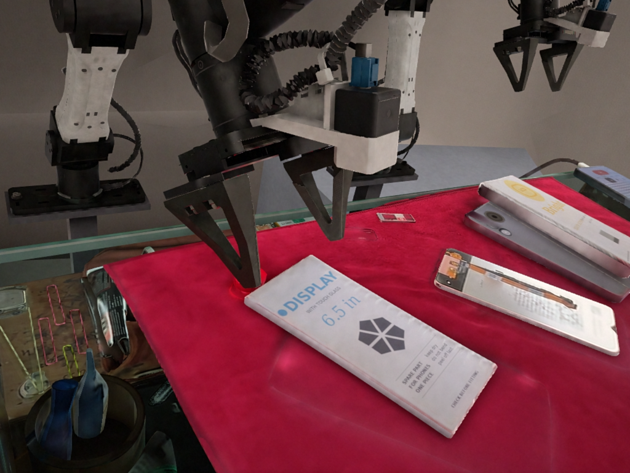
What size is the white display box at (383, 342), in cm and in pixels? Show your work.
True size ≈ 17.5 cm
Edge pixels: (278, 274), (474, 402)
Size in pixels = √((474 − 278)² + (402 − 274)²) = 234 px
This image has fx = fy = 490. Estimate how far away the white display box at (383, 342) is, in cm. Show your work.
Depth = focal length × true size / size in pixels = 490 × 17.5 / 234 = 36.6 cm
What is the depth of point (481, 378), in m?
0.354
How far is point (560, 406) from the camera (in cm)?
35.5
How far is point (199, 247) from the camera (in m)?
0.427
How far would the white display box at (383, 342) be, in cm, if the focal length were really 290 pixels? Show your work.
Depth = focal length × true size / size in pixels = 290 × 17.5 / 234 = 21.7 cm
